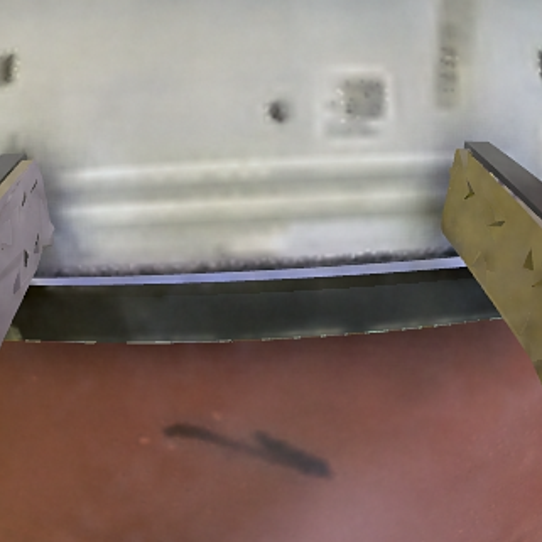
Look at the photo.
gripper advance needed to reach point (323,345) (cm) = 0.8
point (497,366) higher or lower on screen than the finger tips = lower
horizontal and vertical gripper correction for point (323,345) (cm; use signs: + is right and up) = (1.6, -4.0)
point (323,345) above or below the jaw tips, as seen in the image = below
